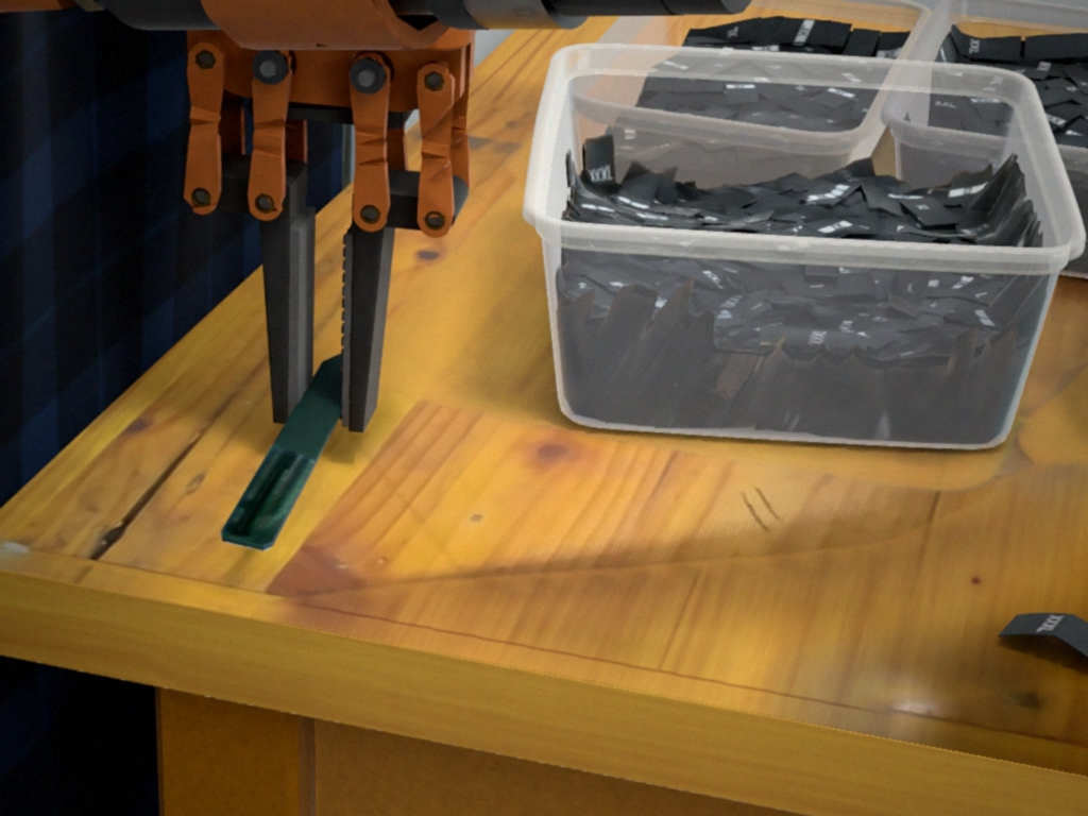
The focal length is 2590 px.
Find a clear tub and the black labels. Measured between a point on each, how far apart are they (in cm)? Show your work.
Clear tub: pixel (809, 330), depth ≈ 79.0 cm
Black labels: pixel (833, 187), depth ≈ 91.6 cm
Offset in the image plane ≈ 5.9 cm
Depth offset = 91.6 - 79.0 = 12.6 cm
Distance = sqrt(offset in the image plane^2 + depth offset^2) = sqrt(5.9^2 + 12.6^2) = 13.9 cm
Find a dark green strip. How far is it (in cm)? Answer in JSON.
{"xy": [264, 498], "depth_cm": 72.8}
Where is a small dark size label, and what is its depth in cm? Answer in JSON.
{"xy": [1060, 622], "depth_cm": 71.0}
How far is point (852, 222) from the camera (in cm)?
88.8
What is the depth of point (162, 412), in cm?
81.9
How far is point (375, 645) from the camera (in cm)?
70.5
